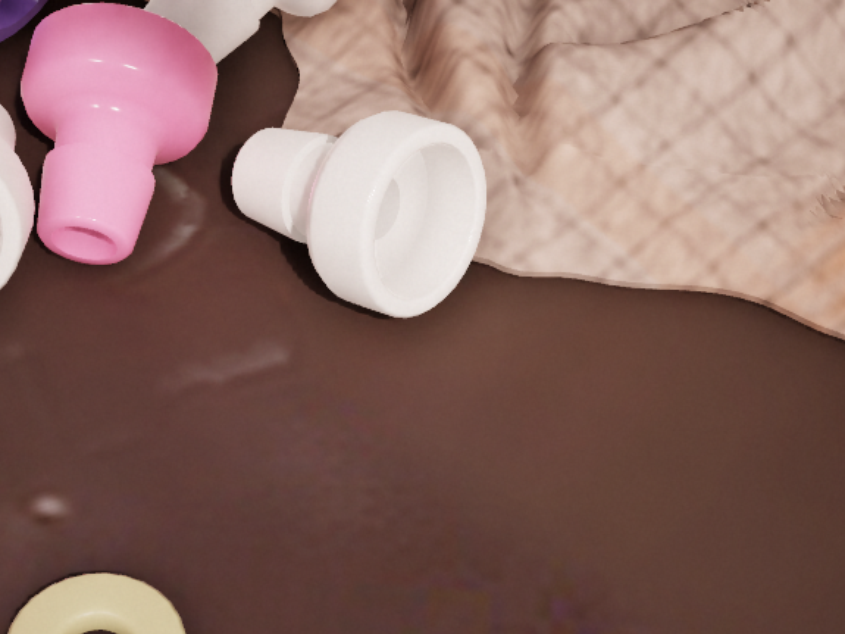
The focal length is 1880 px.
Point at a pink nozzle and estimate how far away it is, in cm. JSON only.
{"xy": [125, 108], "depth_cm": 23.7}
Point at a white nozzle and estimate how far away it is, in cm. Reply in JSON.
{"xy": [384, 246], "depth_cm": 23.8}
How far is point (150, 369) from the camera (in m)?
0.231
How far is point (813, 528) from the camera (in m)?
0.221
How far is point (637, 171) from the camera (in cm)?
24.9
